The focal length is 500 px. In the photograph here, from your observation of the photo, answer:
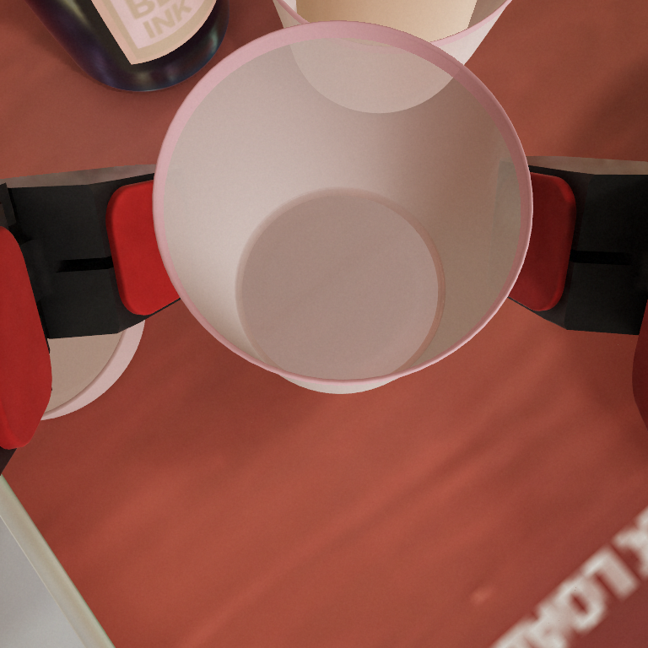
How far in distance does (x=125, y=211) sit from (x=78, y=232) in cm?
1.2

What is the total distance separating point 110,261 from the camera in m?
0.130

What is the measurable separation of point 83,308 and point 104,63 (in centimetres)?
17.0

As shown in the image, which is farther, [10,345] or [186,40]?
[186,40]

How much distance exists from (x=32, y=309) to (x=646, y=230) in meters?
0.130

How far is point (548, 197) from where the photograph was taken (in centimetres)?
12.2

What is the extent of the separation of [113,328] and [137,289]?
12 millimetres

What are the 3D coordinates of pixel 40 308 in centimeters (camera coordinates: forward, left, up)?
(12.5, 7.1, 0.4)

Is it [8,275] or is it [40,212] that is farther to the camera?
[40,212]

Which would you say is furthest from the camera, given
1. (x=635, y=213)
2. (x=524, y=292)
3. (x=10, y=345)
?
(x=524, y=292)

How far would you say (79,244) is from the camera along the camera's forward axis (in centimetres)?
12.1

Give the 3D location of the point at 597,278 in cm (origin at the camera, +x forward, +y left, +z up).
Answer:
(12.0, -6.5, 1.1)

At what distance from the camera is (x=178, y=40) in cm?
23.5

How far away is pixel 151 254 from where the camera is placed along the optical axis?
135 mm

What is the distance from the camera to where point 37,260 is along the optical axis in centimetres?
12.0

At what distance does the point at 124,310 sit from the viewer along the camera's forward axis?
5.16 inches

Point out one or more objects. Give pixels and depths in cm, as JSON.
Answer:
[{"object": "translucent plastic cup", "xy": [325, 181], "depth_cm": 21.8}]

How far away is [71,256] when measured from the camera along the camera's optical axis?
121mm
